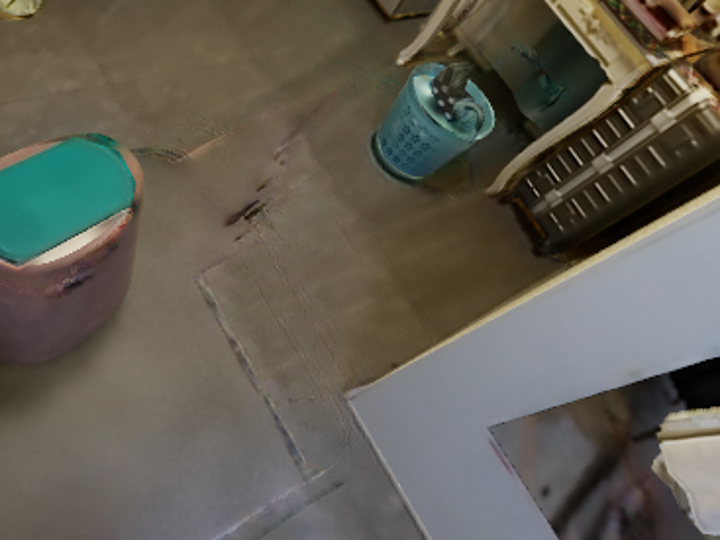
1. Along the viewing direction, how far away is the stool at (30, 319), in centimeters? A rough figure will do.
around 100 centimeters
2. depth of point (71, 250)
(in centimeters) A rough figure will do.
around 93 centimeters
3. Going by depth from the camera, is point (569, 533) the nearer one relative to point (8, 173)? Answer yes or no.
no
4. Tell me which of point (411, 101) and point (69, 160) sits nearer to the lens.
point (69, 160)
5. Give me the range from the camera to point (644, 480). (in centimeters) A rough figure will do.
around 104 centimeters
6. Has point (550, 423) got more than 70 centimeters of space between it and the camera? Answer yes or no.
yes
